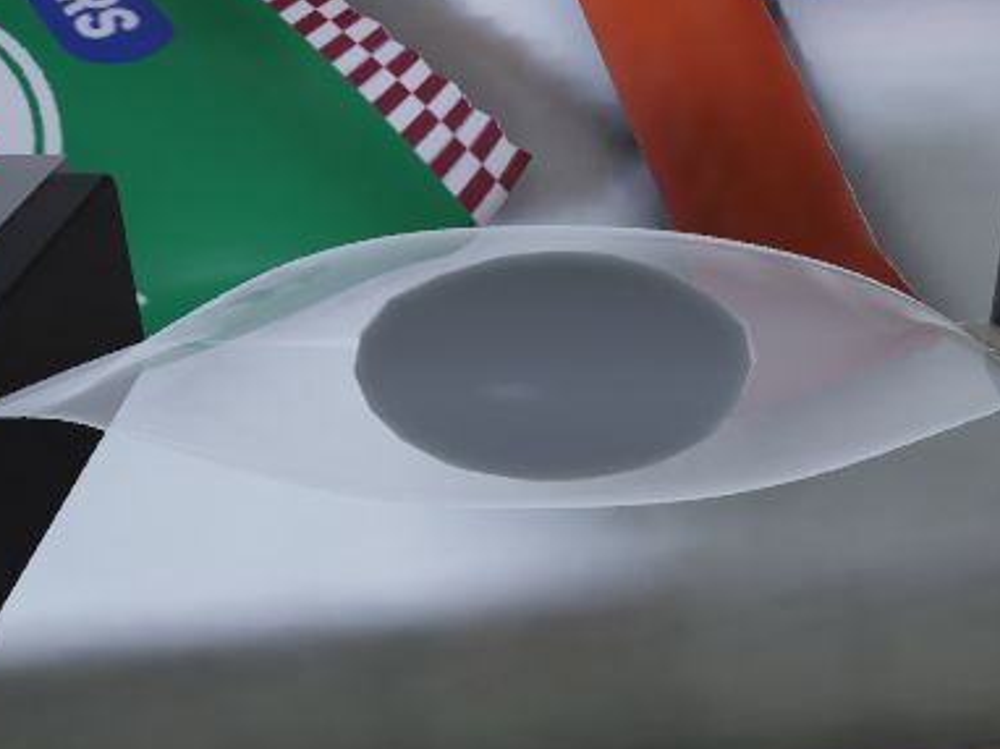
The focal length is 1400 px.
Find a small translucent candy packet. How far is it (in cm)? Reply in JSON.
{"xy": [734, 391], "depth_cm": 6.3}
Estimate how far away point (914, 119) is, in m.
0.202
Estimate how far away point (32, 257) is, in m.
0.069
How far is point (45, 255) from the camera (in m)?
0.070
